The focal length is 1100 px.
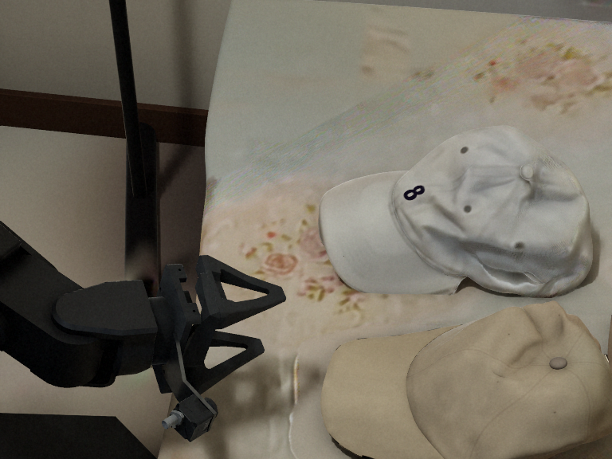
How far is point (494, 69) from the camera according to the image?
4.498 ft

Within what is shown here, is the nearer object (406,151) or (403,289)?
(403,289)

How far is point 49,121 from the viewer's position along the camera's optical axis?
201.2 cm

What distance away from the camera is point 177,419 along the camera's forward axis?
2.840 ft

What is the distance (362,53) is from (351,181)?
0.847ft

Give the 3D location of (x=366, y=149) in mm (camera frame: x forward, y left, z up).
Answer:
(1267, -70, 93)

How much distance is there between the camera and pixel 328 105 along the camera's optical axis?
4.319 ft

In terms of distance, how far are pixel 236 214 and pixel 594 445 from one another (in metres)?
0.443

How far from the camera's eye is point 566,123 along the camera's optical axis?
51.48 inches

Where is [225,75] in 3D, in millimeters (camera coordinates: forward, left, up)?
(1349, 100, 190)

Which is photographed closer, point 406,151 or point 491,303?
point 491,303

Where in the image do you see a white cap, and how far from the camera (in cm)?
(444, 213), 108.8 cm

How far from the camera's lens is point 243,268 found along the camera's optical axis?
1139 mm

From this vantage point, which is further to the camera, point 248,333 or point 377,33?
point 377,33

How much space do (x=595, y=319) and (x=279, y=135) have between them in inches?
16.46

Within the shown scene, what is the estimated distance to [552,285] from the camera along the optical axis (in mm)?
1118

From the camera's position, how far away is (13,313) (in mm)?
868

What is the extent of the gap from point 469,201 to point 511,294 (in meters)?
0.121
